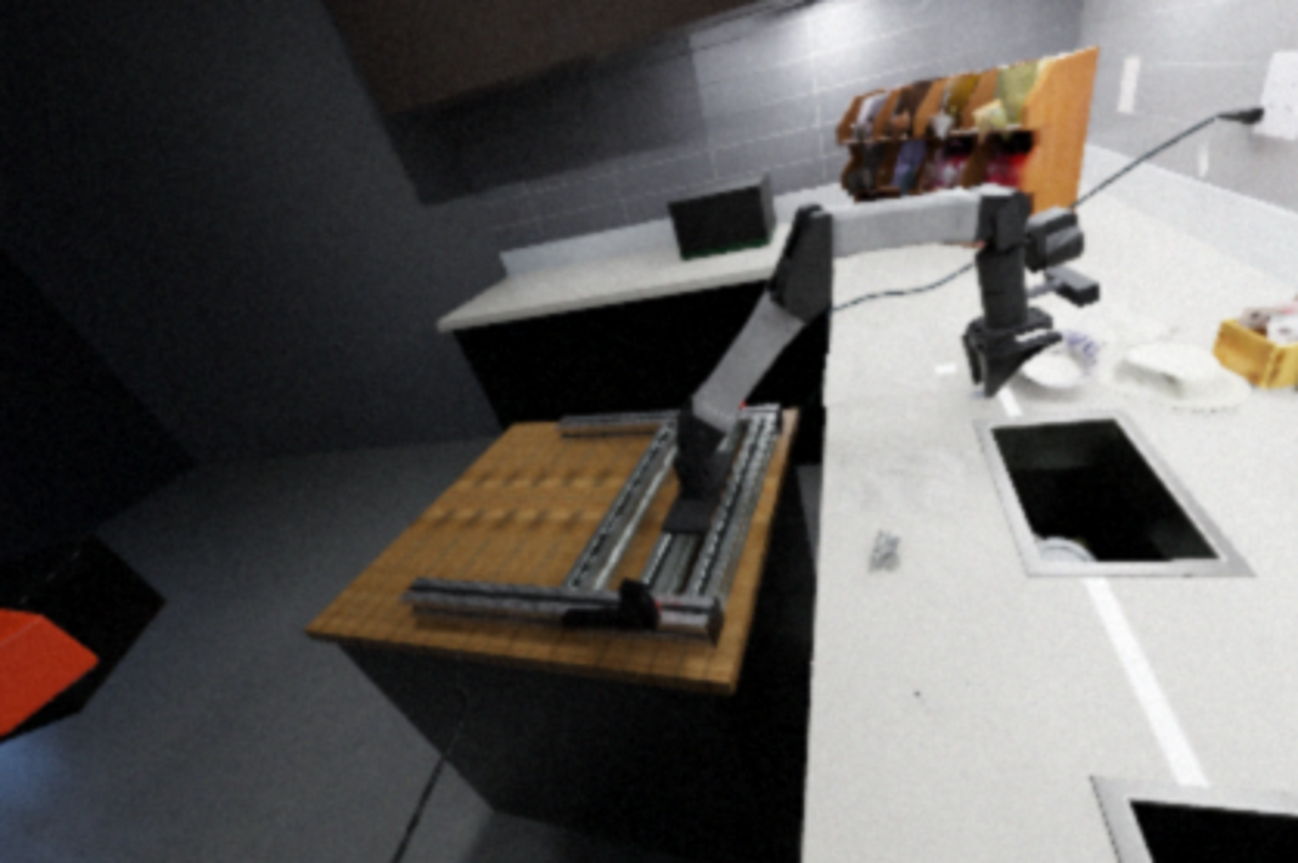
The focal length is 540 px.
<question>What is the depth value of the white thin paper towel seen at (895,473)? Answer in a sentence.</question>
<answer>The white thin paper towel seen at (895,473) lies at roughly 705 mm from the camera.</answer>
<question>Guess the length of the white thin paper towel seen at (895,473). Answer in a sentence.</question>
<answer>The true length of the white thin paper towel seen at (895,473), not its pixel size, is 158 mm.</answer>
